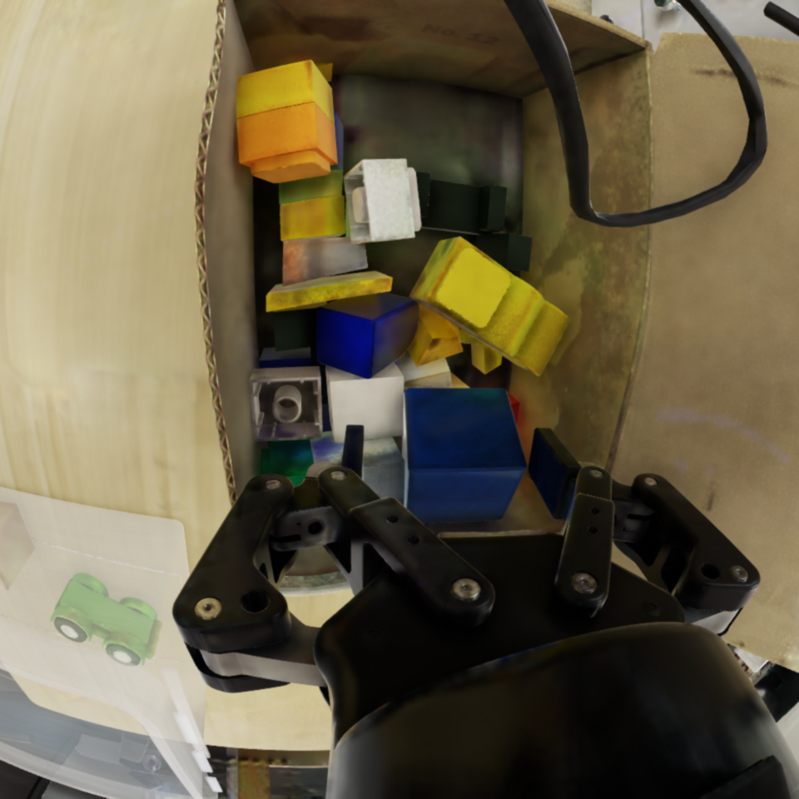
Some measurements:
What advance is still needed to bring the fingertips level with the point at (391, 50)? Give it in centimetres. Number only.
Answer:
3.4
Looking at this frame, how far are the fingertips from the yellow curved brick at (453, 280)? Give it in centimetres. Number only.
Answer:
6.6
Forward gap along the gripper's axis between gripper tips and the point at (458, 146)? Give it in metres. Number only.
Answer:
0.080
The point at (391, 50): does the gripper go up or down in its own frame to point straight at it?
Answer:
up
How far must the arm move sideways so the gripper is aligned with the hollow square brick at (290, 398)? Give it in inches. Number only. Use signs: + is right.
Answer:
-2.7
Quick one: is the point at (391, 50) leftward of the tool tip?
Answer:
yep
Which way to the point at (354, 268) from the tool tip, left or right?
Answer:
left
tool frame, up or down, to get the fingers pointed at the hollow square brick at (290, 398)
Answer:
up
